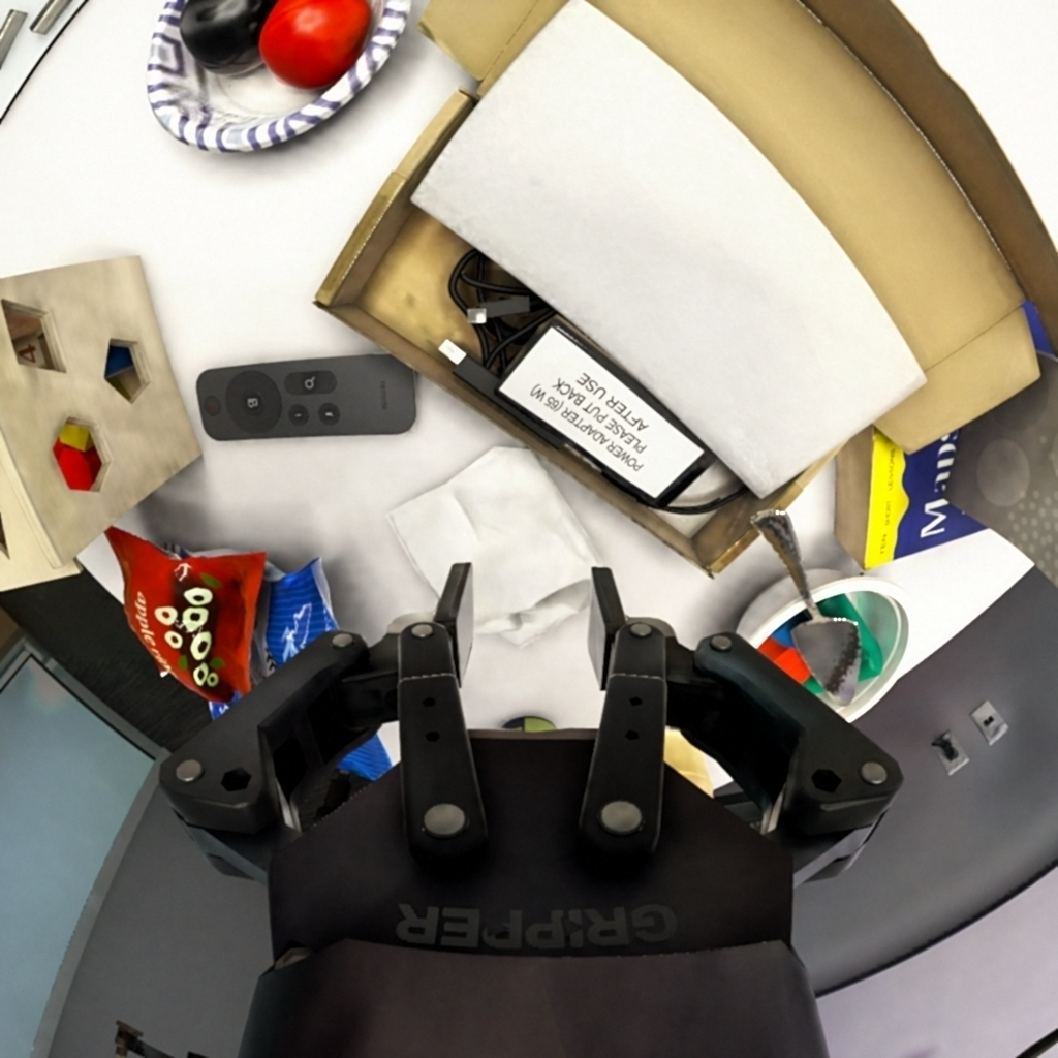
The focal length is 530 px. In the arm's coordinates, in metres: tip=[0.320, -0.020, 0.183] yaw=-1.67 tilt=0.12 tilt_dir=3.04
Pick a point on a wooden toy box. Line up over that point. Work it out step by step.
Wooden toy box: at (35, 421)
Going straight down, the gripper lands at: (530, 435)
Error right in the image ≈ -0.228 m
Error up in the image ≈ 0.062 m
Image right, in the arm's axes = (cos(yaw), sin(yaw)) = (cos(-1.67), sin(-1.67)) = (-0.099, -0.995)
Image up, in the arm's axes = (-sin(yaw), cos(yaw)) = (0.995, -0.099)
Move = error right · image right + error up · image up = -0.228 · (-0.099, -0.995) + 0.062 · (0.995, -0.099) = (0.084, 0.221) m
Target = tip + move = (0.320, -0.020) + (0.084, 0.221) = (0.404, 0.201) m
Length of the move = √(0.084² + 0.221²) = 0.236 m
Already lined up (within 0.02 m)? 0.236 ≥ 0.02, so no
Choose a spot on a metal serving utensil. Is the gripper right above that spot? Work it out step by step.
Metal serving utensil: at (837, 651)
Going straight down, the gripper lands at: (530, 435)
Error right in the image ≈ 0.208 m
Error up in the image ≈ -0.123 m
Image right, in the arm's axes = (cos(yaw), sin(yaw)) = (cos(-1.67), sin(-1.67)) = (-0.099, -0.995)
Image up, in the arm's axes = (-sin(yaw), cos(yaw)) = (0.995, -0.099)
Move = error right · image right + error up · image up = 0.208 · (-0.099, -0.995) + (-0.123) · (0.995, -0.099) = (-0.143, -0.195) m
Target = tip + move = (0.320, -0.020) + (-0.143, -0.195) = (0.177, -0.215) m
Length of the move = √((-0.143)² + (-0.195)²) = 0.242 m
Lined up (within 0.02 m)? 0.242 ≥ 0.02, so no
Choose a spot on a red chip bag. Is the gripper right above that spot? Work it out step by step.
Red chip bag: at (215, 642)
Going straight down, the gripper lands at: (530, 435)
Error right in the image ≈ -0.200 m
Error up in the image ≈ -0.106 m
Image right, in the arm's axes = (cos(yaw), sin(yaw)) = (cos(-1.67), sin(-1.67)) = (-0.099, -0.995)
Image up, in the arm's axes = (-sin(yaw), cos(yaw)) = (0.995, -0.099)
Move = error right · image right + error up · image up = -0.200 · (-0.099, -0.995) + (-0.106) · (0.995, -0.099) = (-0.086, 0.209) m
Target = tip + move = (0.320, -0.020) + (-0.086, 0.209) = (0.234, 0.189) m
Length of the move = √((-0.086)² + 0.209²) = 0.226 m
Lined up (within 0.02 m)? 0.226 ≥ 0.02, so no
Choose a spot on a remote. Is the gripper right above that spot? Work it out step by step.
Remote: at (277, 402)
Going straight down, the gripper lands at: (530, 435)
Error right in the image ≈ -0.147 m
Error up in the image ≈ 0.028 m
Image right, in the arm's axes = (cos(yaw), sin(yaw)) = (cos(-1.67), sin(-1.67)) = (-0.099, -0.995)
Image up, in the arm's axes = (-sin(yaw), cos(yaw)) = (0.995, -0.099)
Move = error right · image right + error up · image up = -0.147 · (-0.099, -0.995) + 0.028 · (0.995, -0.099) = (0.042, 0.143) m
Target = tip + move = (0.320, -0.020) + (0.042, 0.143) = (0.362, 0.123) m
Length of the move = √(0.042² + 0.143²) = 0.149 m
Lined up (within 0.02 m)? 0.149 ≥ 0.02, so no
